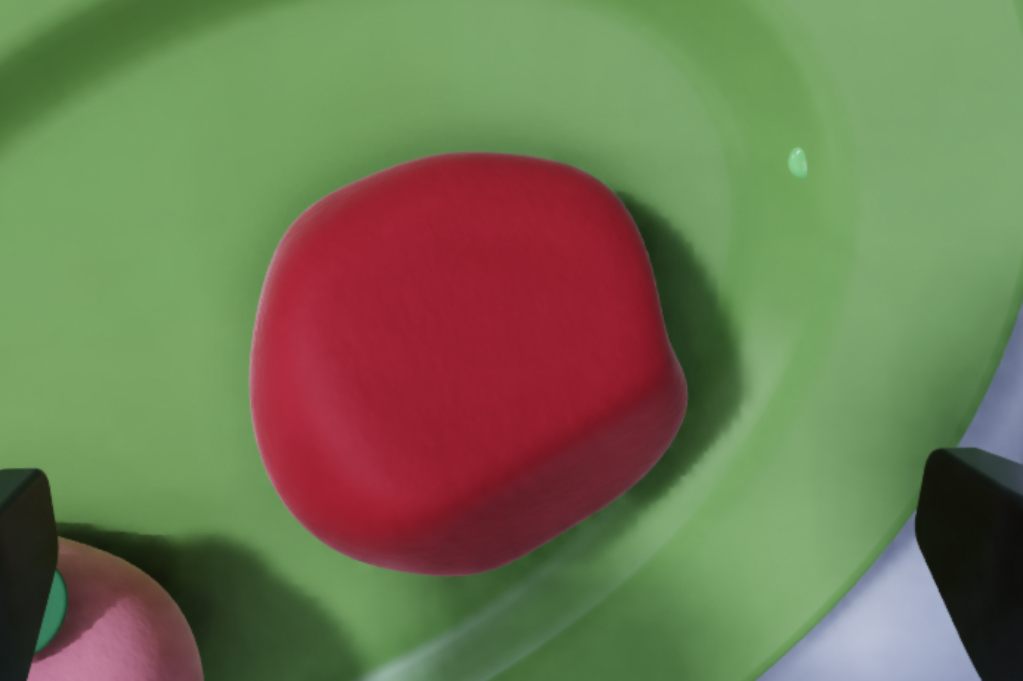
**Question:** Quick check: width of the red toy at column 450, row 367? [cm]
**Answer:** ~5 centimetres

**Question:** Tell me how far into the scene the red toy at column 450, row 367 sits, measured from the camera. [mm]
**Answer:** ~119 millimetres

